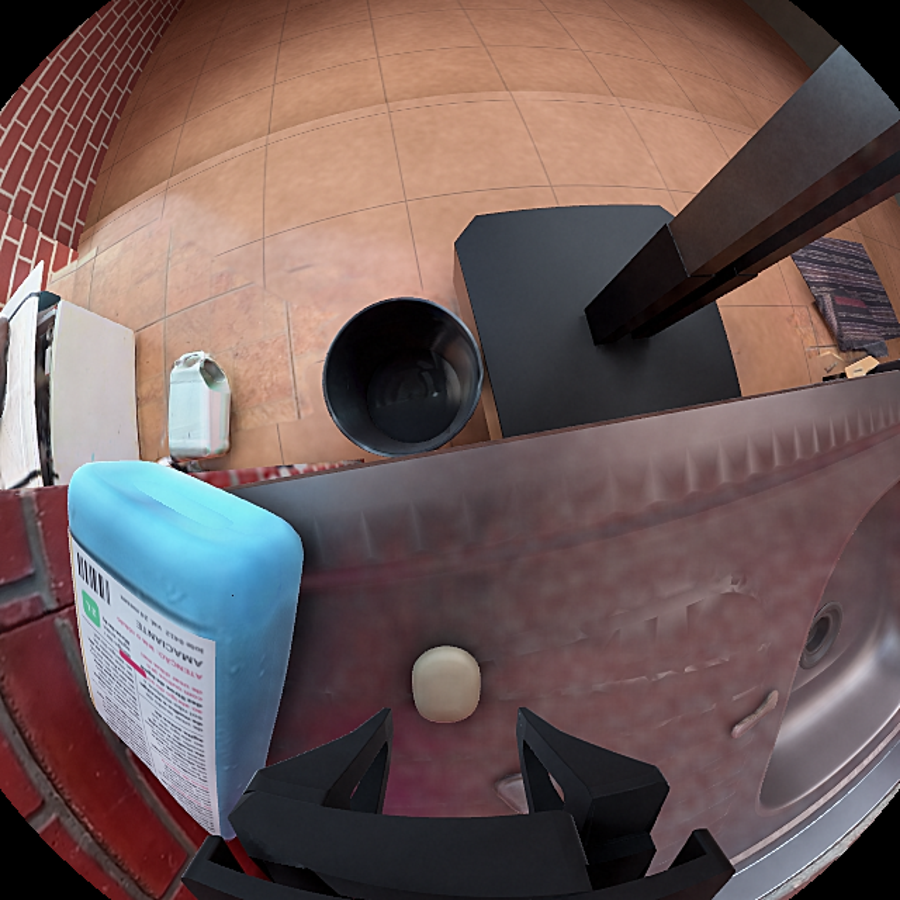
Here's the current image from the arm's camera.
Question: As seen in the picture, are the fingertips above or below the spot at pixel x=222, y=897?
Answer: The fingertips appear above the spot at pixel x=222, y=897 in the picture.

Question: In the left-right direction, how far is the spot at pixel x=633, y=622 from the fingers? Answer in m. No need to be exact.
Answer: Roughly 0.08 m right.

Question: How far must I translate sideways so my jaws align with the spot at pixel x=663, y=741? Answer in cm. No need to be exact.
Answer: My estimate is 12 cm right.

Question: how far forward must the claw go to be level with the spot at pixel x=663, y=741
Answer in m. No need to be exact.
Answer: About 0.03 m along the axis.

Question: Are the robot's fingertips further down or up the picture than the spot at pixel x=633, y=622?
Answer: In the picture, the robot's fingertips appear further down.

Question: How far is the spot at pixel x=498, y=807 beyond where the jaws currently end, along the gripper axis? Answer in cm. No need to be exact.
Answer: Approx. 3 cm.

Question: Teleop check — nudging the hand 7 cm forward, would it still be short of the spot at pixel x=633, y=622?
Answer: Nope.

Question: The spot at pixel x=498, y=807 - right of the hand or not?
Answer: Yep.

